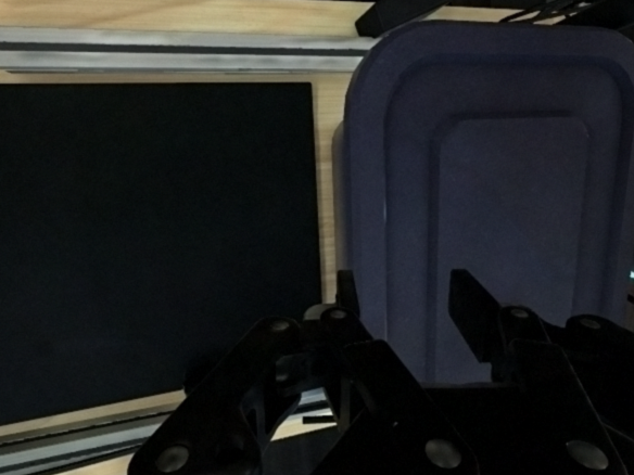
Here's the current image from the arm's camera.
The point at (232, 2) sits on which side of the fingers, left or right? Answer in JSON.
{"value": "left"}
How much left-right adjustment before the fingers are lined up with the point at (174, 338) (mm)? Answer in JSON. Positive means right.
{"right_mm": -226}
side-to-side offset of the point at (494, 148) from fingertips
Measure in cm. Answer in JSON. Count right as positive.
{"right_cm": 10.3}
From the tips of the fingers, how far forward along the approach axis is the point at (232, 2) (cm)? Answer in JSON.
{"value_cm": 33.7}
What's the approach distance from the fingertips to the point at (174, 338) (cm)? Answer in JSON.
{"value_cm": 26.7}
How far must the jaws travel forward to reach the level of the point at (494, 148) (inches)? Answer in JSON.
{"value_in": 6.0}
